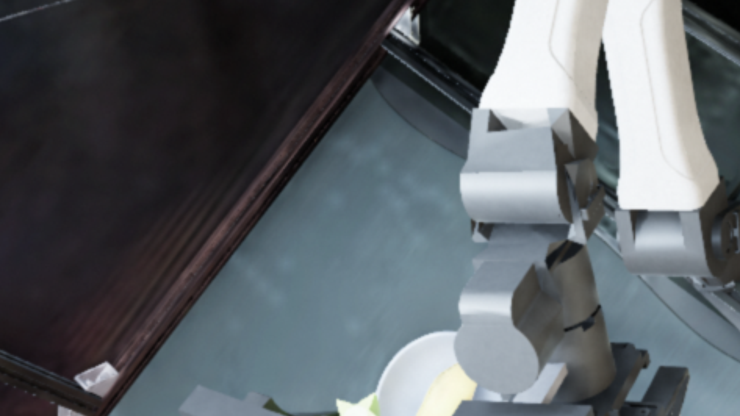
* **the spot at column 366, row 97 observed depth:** 1.81 metres.
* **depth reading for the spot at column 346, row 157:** 1.80 metres.
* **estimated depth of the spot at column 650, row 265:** 1.47 metres.
